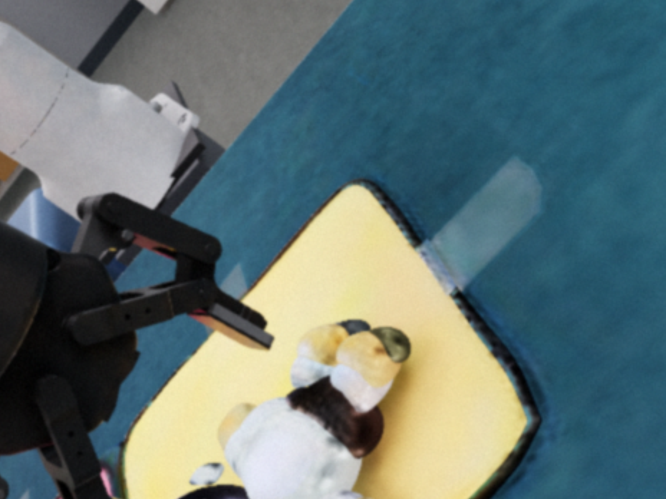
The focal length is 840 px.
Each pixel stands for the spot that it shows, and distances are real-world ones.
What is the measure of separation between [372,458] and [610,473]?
142mm

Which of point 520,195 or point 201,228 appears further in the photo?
point 201,228

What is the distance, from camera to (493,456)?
1.333 feet

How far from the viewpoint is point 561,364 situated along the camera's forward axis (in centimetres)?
40.9

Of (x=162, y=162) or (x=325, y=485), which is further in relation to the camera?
(x=162, y=162)

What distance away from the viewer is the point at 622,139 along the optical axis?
45.7cm

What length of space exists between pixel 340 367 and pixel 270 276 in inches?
7.84

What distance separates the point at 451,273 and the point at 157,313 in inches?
8.37

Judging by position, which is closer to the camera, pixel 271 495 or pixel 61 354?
pixel 61 354

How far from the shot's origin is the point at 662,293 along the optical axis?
15.36 inches

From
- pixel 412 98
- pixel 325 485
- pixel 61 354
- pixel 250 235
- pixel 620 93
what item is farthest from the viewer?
pixel 250 235

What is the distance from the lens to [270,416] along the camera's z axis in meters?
0.46

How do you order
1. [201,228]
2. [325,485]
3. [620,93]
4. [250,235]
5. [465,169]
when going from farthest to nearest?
[201,228] → [250,235] → [465,169] → [620,93] → [325,485]

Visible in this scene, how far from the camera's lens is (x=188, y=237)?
1.173 ft

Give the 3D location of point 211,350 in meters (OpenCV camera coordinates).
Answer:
(-0.094, 0.078, 0.646)

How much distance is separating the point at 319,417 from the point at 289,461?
3.0 cm

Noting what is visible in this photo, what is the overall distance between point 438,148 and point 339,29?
25.6 cm

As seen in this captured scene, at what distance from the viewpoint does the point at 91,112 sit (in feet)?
2.75

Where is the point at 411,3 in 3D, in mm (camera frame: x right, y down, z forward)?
(65, -205, 707)

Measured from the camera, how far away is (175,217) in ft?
2.73

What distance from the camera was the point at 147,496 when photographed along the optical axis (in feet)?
1.99

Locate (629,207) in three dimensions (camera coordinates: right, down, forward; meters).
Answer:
(0.150, -0.021, 0.430)

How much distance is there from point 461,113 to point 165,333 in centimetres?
32.0
